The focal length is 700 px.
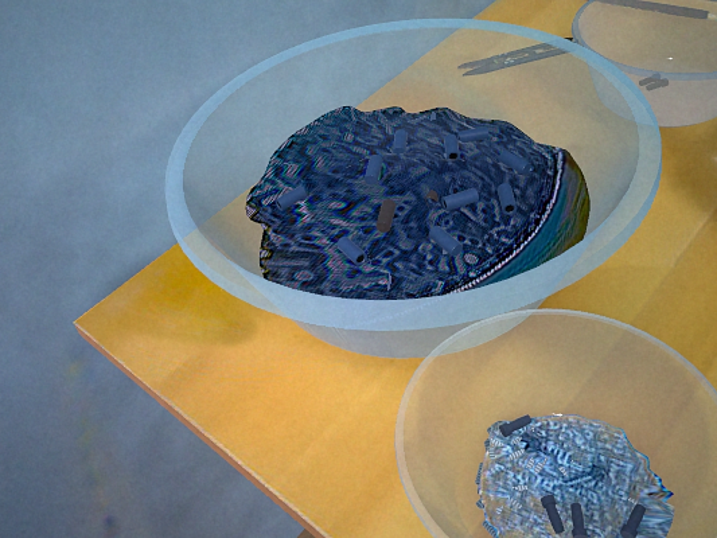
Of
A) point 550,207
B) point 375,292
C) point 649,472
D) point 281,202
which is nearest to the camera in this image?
point 649,472

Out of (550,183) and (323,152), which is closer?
(550,183)

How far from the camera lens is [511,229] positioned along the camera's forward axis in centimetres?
40.5

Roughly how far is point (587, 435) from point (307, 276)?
0.18 meters

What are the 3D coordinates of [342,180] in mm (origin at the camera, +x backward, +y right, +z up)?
(-448, -10, 57)

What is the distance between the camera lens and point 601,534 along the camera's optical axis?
316 millimetres

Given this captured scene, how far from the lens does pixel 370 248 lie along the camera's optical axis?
40.8 cm

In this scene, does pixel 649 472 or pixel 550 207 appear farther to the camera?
pixel 550 207

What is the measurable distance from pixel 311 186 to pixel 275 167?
40 millimetres

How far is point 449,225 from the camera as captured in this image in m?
0.40

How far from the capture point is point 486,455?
35.1 cm

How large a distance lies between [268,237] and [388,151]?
0.320 feet

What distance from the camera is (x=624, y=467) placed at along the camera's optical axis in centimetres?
33.7

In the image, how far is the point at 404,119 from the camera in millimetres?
517

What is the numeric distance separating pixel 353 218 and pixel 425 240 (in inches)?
2.05

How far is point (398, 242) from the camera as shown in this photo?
39.8 cm

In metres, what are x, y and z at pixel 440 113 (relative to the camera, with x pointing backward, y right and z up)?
(-0.517, 0.060, 0.115)

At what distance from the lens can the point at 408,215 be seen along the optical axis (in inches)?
16.02

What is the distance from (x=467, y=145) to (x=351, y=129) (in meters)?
0.09

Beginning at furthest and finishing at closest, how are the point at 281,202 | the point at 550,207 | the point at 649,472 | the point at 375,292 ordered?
the point at 281,202, the point at 550,207, the point at 375,292, the point at 649,472

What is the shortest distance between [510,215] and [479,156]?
0.06 metres

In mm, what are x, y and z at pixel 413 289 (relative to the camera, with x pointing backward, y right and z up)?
(-385, 30, -11)
